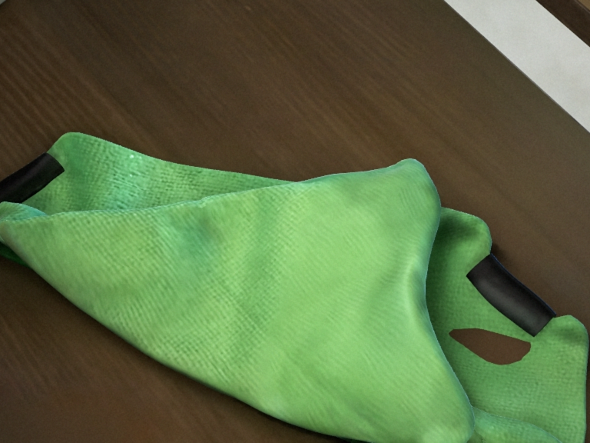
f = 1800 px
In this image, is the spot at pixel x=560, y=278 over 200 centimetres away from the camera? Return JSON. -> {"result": false}
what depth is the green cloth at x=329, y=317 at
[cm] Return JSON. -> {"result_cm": 70.3}
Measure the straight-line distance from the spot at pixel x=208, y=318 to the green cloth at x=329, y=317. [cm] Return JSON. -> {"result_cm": 5.5}
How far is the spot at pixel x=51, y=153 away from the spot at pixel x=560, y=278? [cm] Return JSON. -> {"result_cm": 23.0}
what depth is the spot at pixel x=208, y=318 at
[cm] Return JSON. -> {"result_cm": 72.7}
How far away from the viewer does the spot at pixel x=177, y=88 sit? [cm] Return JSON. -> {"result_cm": 82.8}
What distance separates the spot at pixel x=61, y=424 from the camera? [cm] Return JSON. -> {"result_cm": 70.6}
